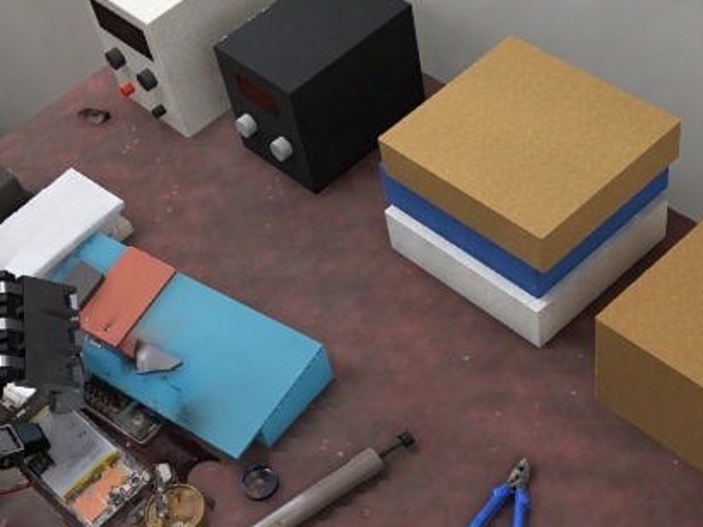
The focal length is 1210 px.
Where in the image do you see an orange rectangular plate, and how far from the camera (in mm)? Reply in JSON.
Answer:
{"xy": [129, 291], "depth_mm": 1140}

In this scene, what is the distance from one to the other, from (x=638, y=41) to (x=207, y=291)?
563 mm

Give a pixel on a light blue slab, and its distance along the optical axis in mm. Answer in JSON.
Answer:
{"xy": [245, 380], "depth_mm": 1049}

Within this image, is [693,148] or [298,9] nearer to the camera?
[298,9]

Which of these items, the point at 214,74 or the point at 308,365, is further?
the point at 214,74

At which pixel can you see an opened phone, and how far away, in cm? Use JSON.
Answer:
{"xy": [79, 481], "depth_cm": 104.1}

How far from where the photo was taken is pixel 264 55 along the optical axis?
118.3 cm

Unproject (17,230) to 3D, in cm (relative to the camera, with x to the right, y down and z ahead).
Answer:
(-33.6, -3.3, 121.4)

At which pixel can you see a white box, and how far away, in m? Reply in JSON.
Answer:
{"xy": [645, 223], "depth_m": 1.086}

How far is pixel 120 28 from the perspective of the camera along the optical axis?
1277mm

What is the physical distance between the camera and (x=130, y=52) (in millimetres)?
1301

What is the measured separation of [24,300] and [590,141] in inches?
19.08

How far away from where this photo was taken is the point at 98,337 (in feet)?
3.675

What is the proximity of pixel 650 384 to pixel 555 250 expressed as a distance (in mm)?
132

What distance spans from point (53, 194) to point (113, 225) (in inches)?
2.91

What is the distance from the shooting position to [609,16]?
4.412 feet

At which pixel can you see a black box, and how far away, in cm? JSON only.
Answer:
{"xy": [341, 60], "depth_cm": 116.6}

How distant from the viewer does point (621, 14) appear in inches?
52.49

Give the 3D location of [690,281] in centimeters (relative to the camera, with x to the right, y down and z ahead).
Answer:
(26.1, 1.5, 95.0)

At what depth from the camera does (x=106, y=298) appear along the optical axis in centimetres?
114.4

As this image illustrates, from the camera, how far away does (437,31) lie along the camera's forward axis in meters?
1.529
